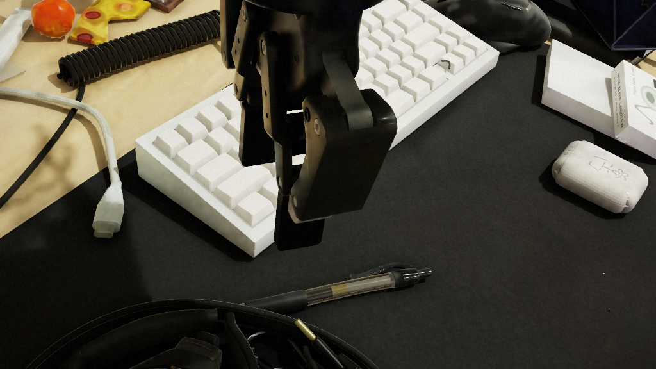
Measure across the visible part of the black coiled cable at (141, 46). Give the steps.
Actual size ≈ 2.6 cm
Edges: (137, 32), (146, 60)
Size in the image = √((146 − 137)² + (60 − 32)²) = 29 px
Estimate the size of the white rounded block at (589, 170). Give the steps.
Actual size ≈ 6.4 cm
Edges: (559, 156), (640, 196)
Size in the image = √((640 − 559)² + (196 − 156)²) = 90 px
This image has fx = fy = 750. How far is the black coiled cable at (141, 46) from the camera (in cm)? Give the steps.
Distance from the camera = focal length × actual size ÷ size in the image = 750 × 2.6 ÷ 29 = 67.2 cm
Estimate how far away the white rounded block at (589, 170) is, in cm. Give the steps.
Distance from the camera = focal length × actual size ÷ size in the image = 750 × 6.4 ÷ 90 = 53.3 cm
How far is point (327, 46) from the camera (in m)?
0.263
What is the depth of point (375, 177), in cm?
28.1
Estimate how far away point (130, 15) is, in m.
0.684
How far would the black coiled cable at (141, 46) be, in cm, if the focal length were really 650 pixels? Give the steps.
Distance from the camera = focal length × actual size ÷ size in the image = 650 × 2.6 ÷ 29 = 58.3 cm
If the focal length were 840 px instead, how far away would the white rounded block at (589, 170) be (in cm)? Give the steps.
Distance from the camera = focal length × actual size ÷ size in the image = 840 × 6.4 ÷ 90 = 59.7 cm
